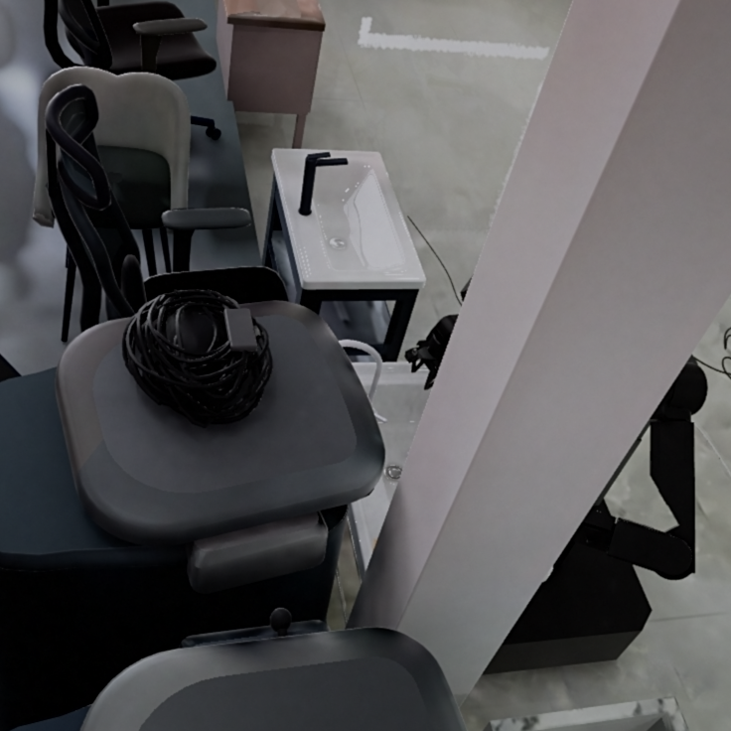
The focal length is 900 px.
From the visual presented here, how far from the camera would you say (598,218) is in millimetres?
991

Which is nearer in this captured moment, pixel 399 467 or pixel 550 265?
pixel 550 265

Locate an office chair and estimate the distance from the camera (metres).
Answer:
[89,192], 1.963 metres

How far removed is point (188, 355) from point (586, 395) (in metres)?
0.727

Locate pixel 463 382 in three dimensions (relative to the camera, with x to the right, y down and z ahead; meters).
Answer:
(0.147, 0.026, 1.351)

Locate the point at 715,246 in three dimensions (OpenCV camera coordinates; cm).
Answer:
(41.1, -13.9, 105.7)

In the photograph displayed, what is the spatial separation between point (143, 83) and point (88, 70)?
0.169 metres

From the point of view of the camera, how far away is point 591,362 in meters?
1.183

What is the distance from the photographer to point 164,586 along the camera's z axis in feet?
5.262

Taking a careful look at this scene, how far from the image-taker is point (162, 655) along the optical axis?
1.346 m

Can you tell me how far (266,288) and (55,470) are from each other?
1.203m

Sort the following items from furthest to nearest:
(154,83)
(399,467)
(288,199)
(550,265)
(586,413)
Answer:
(288,199) → (154,83) → (399,467) → (586,413) → (550,265)

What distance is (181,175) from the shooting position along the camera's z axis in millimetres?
2825

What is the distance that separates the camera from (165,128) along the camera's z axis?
2903 millimetres

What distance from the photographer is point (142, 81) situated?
2845 millimetres

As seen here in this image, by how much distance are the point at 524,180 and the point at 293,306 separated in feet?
2.783

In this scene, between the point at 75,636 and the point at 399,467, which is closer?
the point at 75,636

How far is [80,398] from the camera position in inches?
64.09
